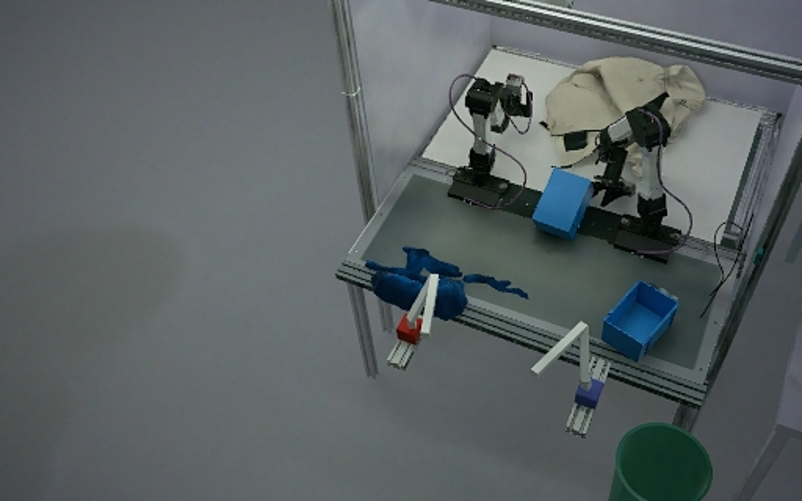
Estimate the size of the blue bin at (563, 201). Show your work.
Physical span ≈ 20.7 cm
Opposite edges: (550, 232), (575, 175)
Span in pixels = √((575 - 550)² + (232 - 175)²) = 62 px
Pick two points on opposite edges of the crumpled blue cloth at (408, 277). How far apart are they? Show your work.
Physical span ≈ 35.5 cm
Opposite edges: (365, 267), (465, 292)
Span in pixels = √((465 - 365)² + (292 - 267)²) = 103 px
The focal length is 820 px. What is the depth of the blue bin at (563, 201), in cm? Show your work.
Depth = focal length · physical span / span in pixels = 820 · 20.7 / 62 = 273.8 cm
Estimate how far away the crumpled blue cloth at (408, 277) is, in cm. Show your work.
Depth = focal length · physical span / span in pixels = 820 · 35.5 / 103 = 282.6 cm
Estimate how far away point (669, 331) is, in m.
2.537
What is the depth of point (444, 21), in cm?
297.2
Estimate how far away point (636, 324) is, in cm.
255.6
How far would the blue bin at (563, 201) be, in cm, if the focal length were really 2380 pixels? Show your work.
Depth = focal length · physical span / span in pixels = 2380 · 20.7 / 62 = 794.6 cm
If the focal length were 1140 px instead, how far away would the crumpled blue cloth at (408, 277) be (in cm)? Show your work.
Depth = focal length · physical span / span in pixels = 1140 · 35.5 / 103 = 392.9 cm
